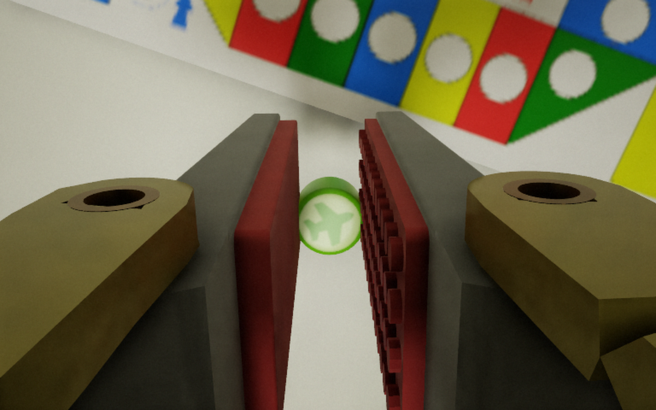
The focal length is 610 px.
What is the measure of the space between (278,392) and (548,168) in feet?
0.342

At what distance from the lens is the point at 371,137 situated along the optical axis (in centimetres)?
8.9

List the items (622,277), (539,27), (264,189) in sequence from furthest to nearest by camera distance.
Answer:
(539,27), (264,189), (622,277)

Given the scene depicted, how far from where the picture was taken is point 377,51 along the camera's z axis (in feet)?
0.438

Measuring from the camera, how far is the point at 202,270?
0.041 meters

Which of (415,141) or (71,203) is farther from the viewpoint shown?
(415,141)

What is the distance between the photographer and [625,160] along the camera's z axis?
0.464ft

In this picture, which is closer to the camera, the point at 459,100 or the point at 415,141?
the point at 415,141

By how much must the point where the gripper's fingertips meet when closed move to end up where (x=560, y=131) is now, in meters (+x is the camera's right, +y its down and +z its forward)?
(0.053, -0.013, 0.035)

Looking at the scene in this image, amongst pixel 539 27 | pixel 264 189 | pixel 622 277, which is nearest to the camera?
pixel 622 277

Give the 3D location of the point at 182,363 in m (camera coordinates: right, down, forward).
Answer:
(-0.009, 0.010, 0.040)

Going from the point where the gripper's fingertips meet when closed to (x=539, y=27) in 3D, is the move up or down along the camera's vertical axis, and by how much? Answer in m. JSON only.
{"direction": "up", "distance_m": 0.035}

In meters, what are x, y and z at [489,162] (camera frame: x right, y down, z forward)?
(0.037, -0.010, 0.141)

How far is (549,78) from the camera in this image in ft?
0.446

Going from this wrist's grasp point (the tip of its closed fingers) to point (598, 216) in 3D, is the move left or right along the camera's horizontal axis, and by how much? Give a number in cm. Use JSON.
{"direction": "right", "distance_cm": 1.6}

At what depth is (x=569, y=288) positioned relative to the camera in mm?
29

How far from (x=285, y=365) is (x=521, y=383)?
3.2 cm

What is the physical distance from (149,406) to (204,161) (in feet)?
0.119

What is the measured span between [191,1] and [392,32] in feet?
0.142

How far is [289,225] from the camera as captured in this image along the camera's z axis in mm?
79

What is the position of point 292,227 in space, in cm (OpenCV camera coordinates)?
(-0.5, 0.3, 8.4)

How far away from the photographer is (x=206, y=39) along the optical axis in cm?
13.2

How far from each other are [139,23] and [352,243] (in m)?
0.069

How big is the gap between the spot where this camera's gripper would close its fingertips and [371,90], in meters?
0.039

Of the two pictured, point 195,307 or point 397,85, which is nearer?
point 195,307

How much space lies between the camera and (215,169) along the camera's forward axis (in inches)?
2.67
